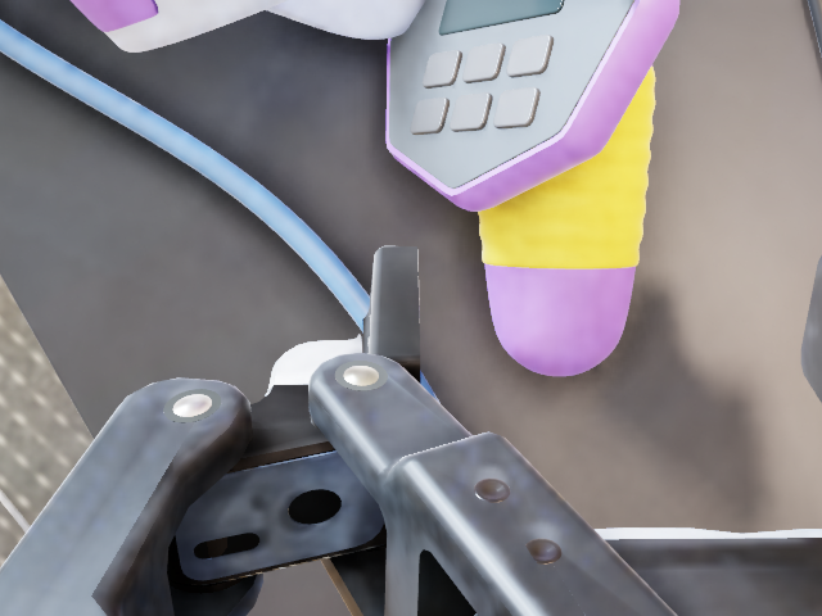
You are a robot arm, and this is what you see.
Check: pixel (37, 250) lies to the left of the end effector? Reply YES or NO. YES
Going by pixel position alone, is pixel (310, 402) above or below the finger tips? In the picture, pixel (310, 402) is below the finger tips.
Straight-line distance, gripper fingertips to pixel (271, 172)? Close to 86 millimeters.
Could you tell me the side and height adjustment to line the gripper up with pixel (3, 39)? Move 118 millimeters to the left and 27 millimeters up to align with pixel (3, 39).
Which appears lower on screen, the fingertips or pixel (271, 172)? In the image, the fingertips appear lower than pixel (271, 172).
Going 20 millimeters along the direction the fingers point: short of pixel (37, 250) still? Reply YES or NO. YES
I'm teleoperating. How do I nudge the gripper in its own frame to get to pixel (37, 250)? In the end effector's own frame, reaching pixel (37, 250) takes a move of 112 millimeters to the left, 14 millimeters down and 51 millimeters forward.
